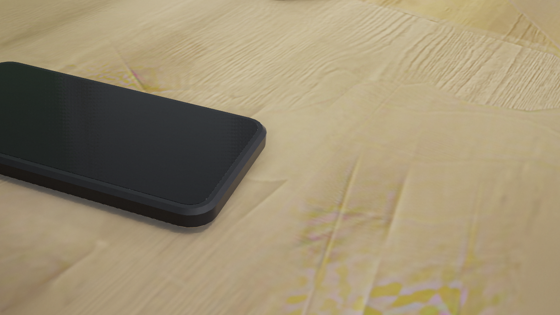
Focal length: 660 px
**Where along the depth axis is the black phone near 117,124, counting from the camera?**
The camera is separated from the black phone near 117,124 by 12.7 inches.

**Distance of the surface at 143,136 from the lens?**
In this image, the depth of the surface at 143,136 is roughly 12.4 inches.

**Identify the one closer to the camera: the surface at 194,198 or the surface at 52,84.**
Between the surface at 52,84 and the surface at 194,198, the nearer to the camera turns out to be the surface at 194,198.

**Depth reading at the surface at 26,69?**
The surface at 26,69 lies at roughly 14.2 inches from the camera.

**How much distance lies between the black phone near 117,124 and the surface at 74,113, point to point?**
The vector from the black phone near 117,124 to the surface at 74,113 has a length of 0.9 inches.

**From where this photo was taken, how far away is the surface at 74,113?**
The depth of the surface at 74,113 is 12.9 inches.

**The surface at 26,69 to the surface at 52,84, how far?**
As the crow flies, the surface at 26,69 to the surface at 52,84 is 0.9 inches.

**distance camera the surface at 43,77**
Measured from the camera, the surface at 43,77 is 14.0 inches away.

